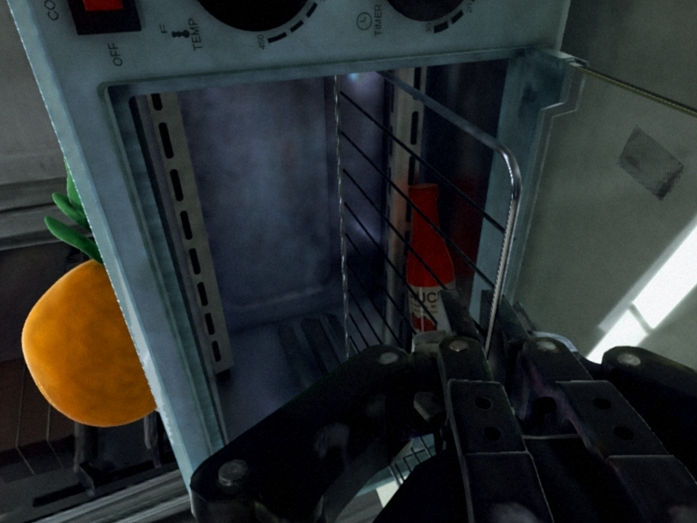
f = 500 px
The surface at x=93, y=2 is at a depth of 13 centimeters.
The z-distance from the camera to the surface at x=201, y=198 is 34 centimeters.
A straight line from the surface at x=510, y=147 to the surface at x=599, y=514 would be 16 centimeters long.
The camera sees the surface at x=306, y=205 at a depth of 37 centimeters.
Straight-line distance, the surface at x=201, y=198 to the surface at x=395, y=395: 26 centimeters.
Straight-line distance, the surface at x=397, y=513 to the surface at x=306, y=205: 30 centimeters.
In the comparison between the surface at x=599, y=514 and the surface at x=510, y=147, the closer to the camera is the surface at x=599, y=514.
